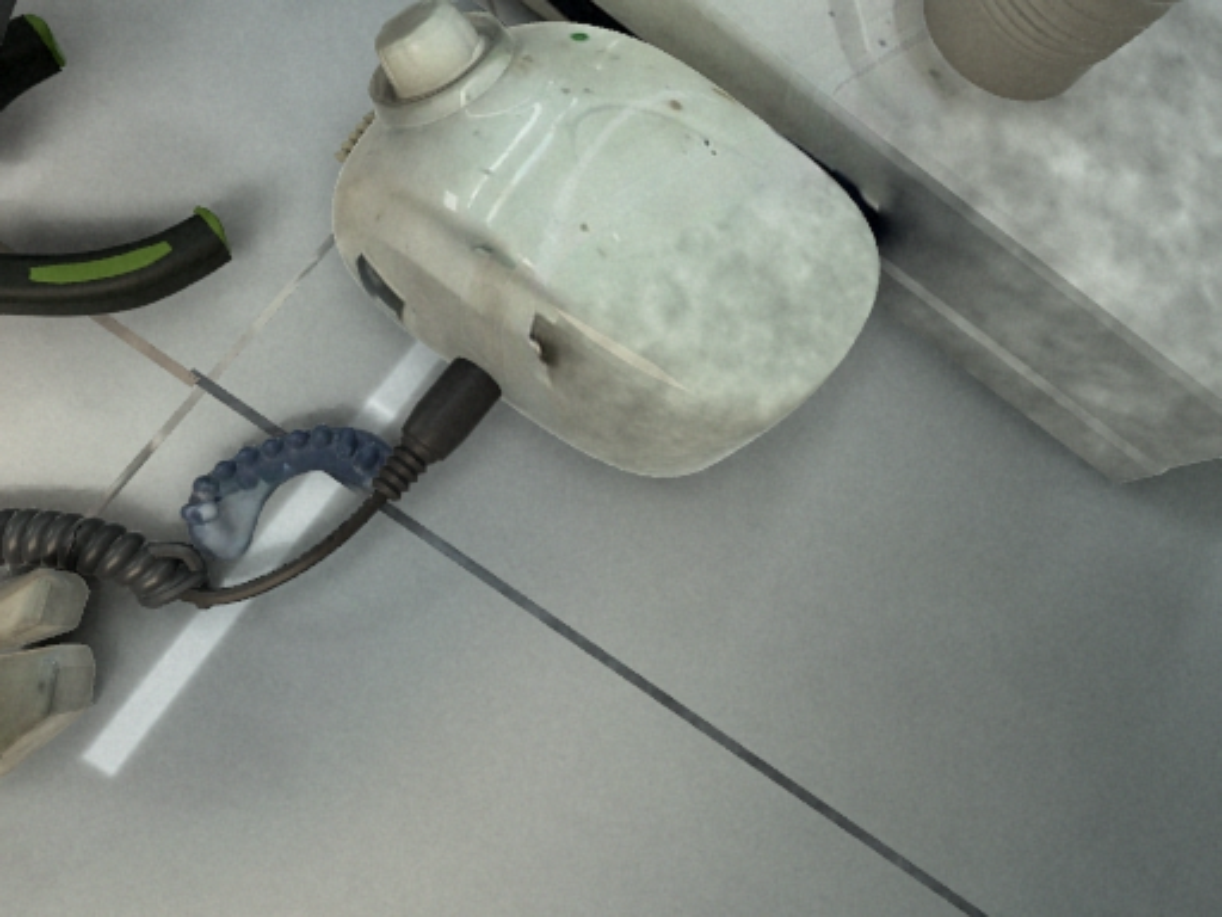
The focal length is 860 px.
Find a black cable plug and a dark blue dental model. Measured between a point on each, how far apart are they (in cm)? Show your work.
Black cable plug: pixel (464, 383), depth ≈ 23.7 cm
Dark blue dental model: pixel (225, 497), depth ≈ 23.3 cm
Offset across the image ≈ 7.1 cm
Depth offset = 23.7 - 23.3 = 0.4 cm
Distance = √(offset across the image² + depth offset²) = √(7.1² + 0.4²) = 7.1 cm
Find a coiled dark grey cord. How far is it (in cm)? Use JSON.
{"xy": [63, 536], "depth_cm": 21.5}
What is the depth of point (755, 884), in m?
0.253
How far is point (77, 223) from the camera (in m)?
0.245
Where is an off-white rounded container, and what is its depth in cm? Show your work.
Pixel: (602, 244)
Edges: (372, 77), (818, 388)
Span in the image = √((818 - 372)² + (388 - 77)²) = 544 px
Real span ≈ 14.6 cm
Distance from the camera = focal length · real span / span in the image = 860 · 14.6 / 544 = 23.1 cm
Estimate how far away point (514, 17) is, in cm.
28.0
